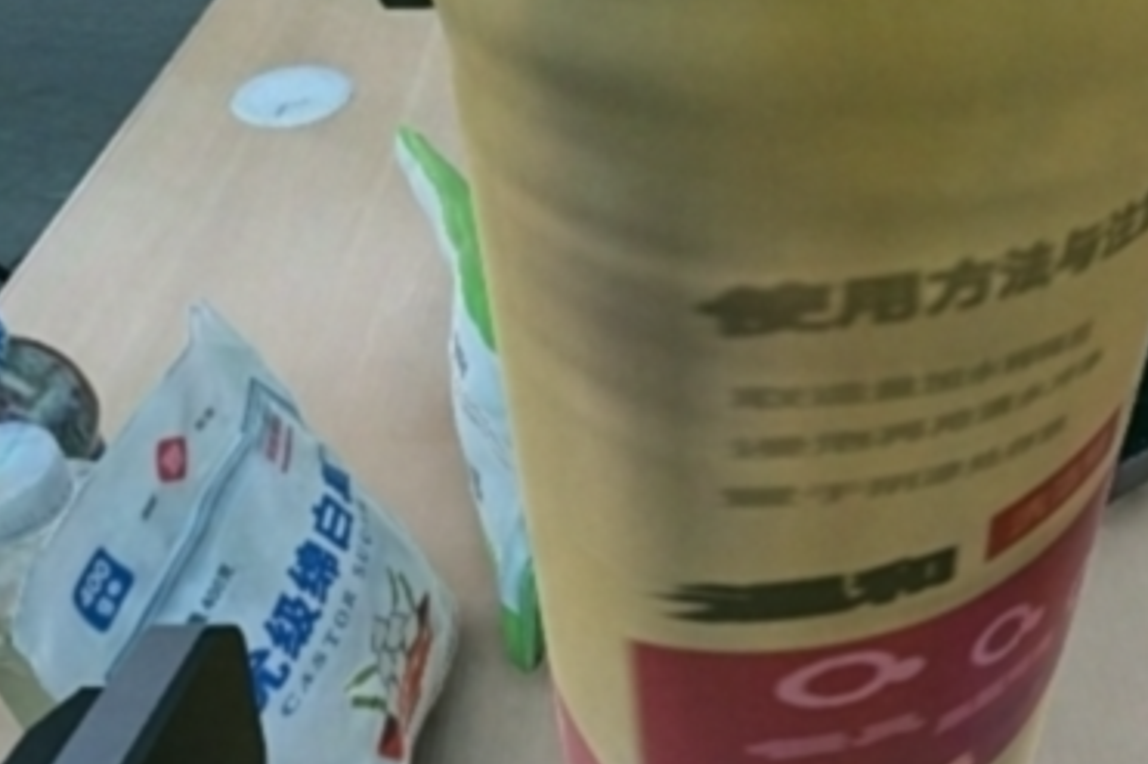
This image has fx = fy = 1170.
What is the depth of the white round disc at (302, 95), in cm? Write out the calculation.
Actual span ≈ 7.5 cm
Edge pixels: (232, 103), (352, 90)
Span in the image = √((352 − 232)² + (103 − 90)²) = 121 px
Depth = focal length × actual span ÷ span in the image = 1170 × 7.5 ÷ 121 = 72.5 cm
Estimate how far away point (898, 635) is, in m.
0.093
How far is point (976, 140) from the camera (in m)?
0.065
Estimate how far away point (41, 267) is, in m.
0.626
